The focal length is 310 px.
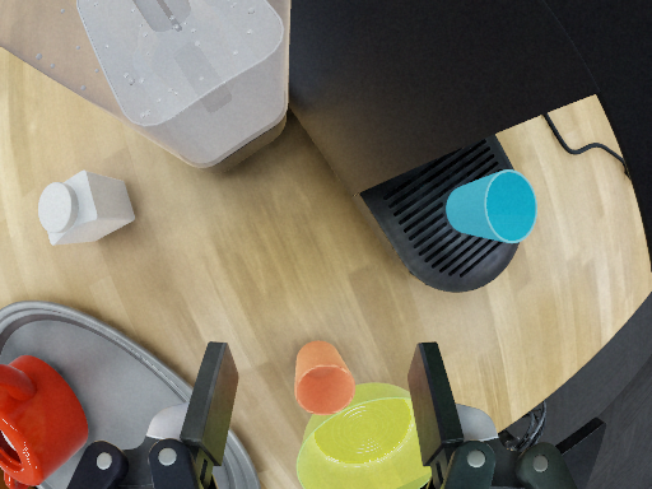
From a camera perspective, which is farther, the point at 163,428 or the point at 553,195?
the point at 553,195

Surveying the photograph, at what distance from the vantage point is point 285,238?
0.222m

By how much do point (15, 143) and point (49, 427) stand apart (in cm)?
25.8

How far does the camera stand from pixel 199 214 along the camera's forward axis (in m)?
0.213

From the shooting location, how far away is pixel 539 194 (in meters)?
0.247

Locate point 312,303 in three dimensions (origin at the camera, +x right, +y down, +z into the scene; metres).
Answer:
(-0.010, 0.043, 0.227)

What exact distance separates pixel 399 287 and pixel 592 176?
0.268 metres

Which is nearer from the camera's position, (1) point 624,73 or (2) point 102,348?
(1) point 624,73

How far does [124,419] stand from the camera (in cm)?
21.1

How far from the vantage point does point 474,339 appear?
9.70 inches

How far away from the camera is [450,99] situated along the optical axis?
0.216ft

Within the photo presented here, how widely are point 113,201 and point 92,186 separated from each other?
0.025 metres

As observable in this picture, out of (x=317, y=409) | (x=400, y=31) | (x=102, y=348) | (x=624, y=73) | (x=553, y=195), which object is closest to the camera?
(x=624, y=73)

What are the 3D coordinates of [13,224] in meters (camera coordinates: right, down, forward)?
(-0.293, -0.018, 0.189)

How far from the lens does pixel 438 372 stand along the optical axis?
87 millimetres

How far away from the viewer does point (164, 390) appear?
0.703ft

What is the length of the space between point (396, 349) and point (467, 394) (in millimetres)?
95
